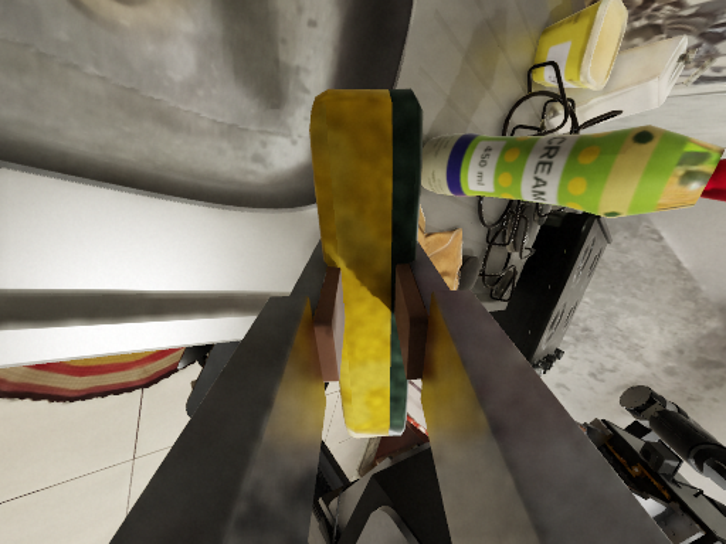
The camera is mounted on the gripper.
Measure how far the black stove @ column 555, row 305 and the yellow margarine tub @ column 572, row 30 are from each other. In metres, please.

Estimated: 0.613 meters.

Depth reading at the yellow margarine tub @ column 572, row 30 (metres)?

Looks like 0.348 meters.

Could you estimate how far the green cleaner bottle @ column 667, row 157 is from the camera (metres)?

It's roughly 0.166 meters from the lens.

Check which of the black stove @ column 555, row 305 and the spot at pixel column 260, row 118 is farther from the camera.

The black stove @ column 555, row 305 is deeper.

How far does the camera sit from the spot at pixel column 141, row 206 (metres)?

It's 0.162 meters away.

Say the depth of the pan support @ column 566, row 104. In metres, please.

It's 0.353 meters away.

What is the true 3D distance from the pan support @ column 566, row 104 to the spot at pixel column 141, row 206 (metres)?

Around 0.500 meters.

